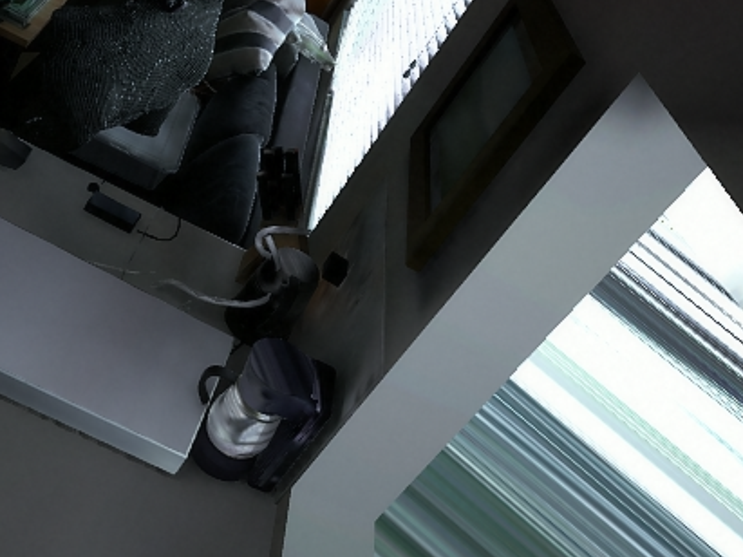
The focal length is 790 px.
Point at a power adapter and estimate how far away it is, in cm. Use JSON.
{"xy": [103, 203], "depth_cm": 169.1}
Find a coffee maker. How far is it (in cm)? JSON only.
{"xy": [282, 371], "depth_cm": 130.4}
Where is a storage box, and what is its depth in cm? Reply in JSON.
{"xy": [149, 174], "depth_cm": 265.7}
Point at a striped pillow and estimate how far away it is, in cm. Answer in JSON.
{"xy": [235, 46], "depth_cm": 308.2}
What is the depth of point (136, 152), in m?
2.581
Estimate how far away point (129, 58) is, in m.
2.125
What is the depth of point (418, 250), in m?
1.278
